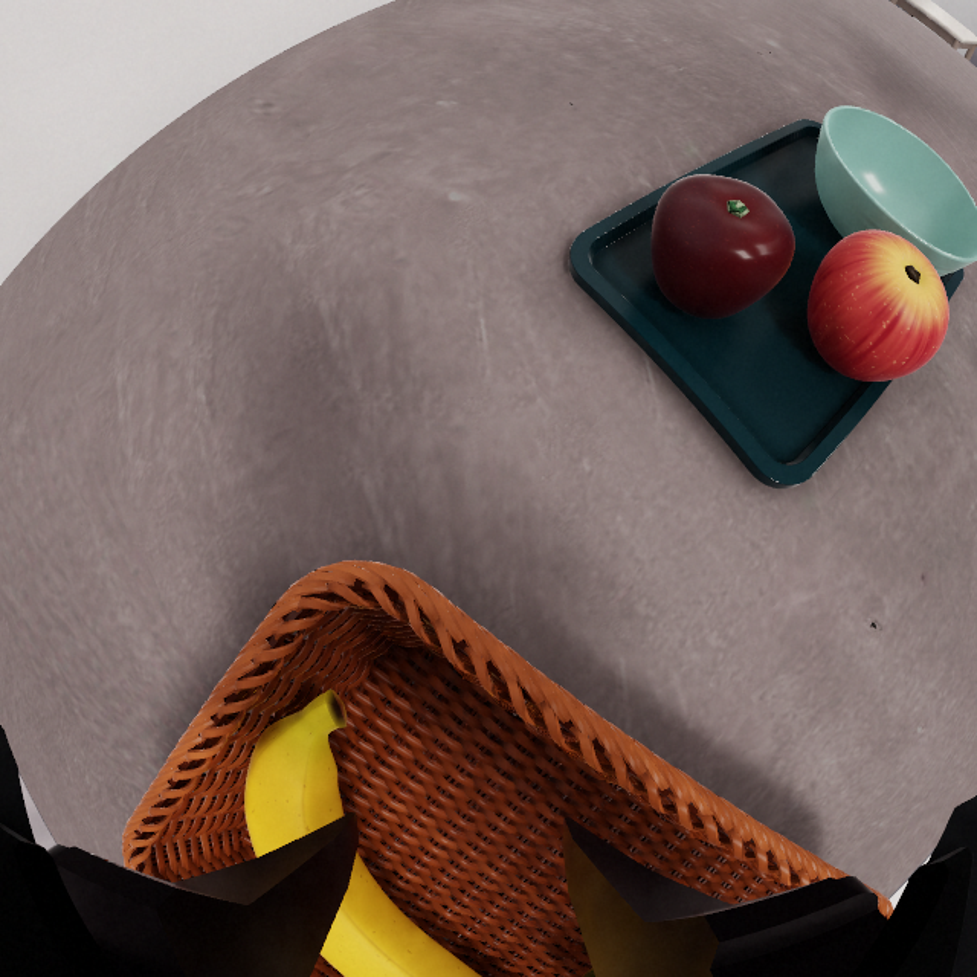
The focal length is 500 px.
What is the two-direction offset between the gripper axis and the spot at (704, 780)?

right: 0.102 metres / down: 0.028 metres

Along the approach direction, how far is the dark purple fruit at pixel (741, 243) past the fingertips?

approx. 0.029 metres

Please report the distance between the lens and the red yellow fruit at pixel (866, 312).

approx. 0.155 metres

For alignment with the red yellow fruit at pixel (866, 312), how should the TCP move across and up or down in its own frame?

right: 0.162 metres / up: 0.169 metres

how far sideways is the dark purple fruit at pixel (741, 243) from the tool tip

right: 0.103 metres

